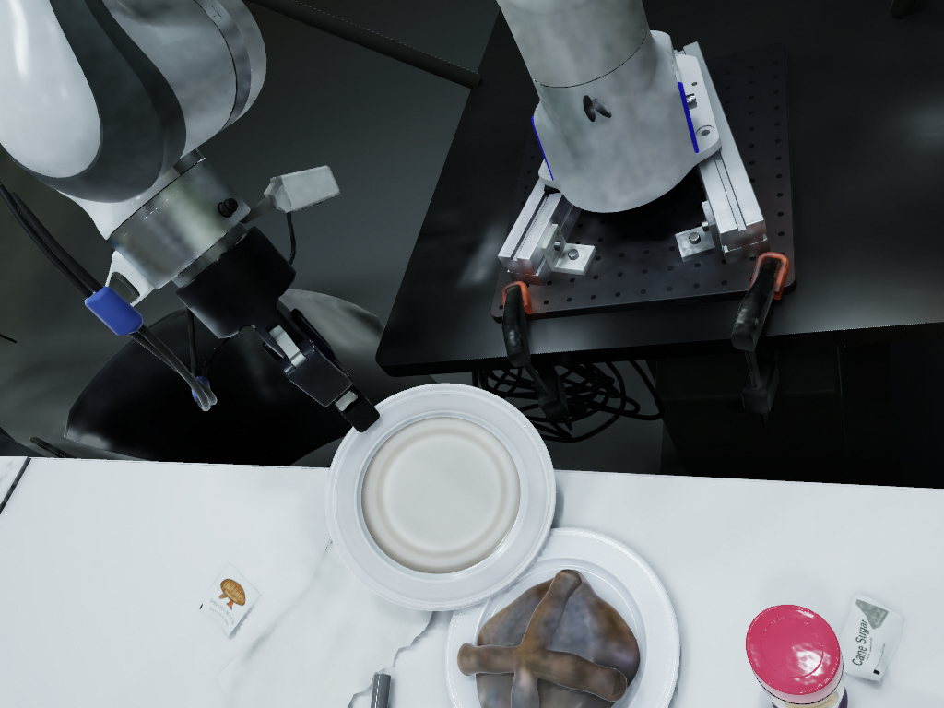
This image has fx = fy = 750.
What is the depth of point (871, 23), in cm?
82.8
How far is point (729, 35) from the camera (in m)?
0.915
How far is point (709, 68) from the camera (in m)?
0.878
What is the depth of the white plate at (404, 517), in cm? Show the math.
Physical size ≈ 19.0 cm
Edges: (358, 579), (523, 414)
Size in pixels = √((523 − 358)² + (579 − 414)²) = 233 px
Distance from the camera = focal length × physical size / size in pixels = 750 × 19.0 / 233 = 61.2 cm
